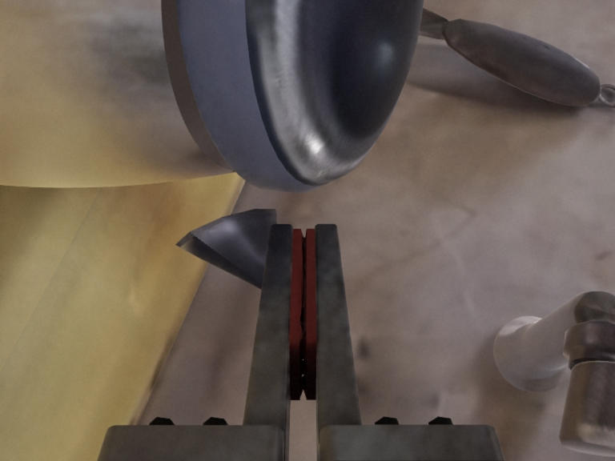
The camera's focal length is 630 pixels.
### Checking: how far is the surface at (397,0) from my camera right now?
155mm

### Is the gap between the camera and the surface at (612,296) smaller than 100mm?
no

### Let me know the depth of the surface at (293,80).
133mm

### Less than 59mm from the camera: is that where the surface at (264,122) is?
no

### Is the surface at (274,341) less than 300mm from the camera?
yes

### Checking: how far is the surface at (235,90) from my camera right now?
131mm

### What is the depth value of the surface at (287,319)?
124mm

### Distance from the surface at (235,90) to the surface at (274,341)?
52mm

